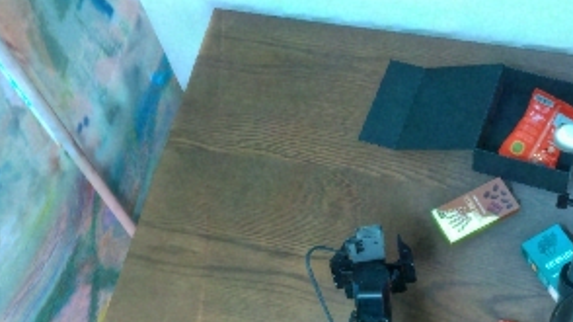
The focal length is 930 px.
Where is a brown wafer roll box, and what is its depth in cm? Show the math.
Location: (470, 219)
Edge pixels: (440, 229), (510, 193)
Size in the image = sqrt((510 - 440)^2 + (229 - 193)^2) = 79 px
Actual size ≈ 14.9 cm
Distance from the camera = focal length * actual size / size in the image = 930 * 14.9 / 79 = 175.4 cm
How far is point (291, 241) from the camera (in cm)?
178.9
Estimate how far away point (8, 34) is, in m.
1.708
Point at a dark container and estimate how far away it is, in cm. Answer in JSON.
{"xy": [423, 118], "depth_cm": 184.9}
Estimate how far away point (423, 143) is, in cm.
181.3
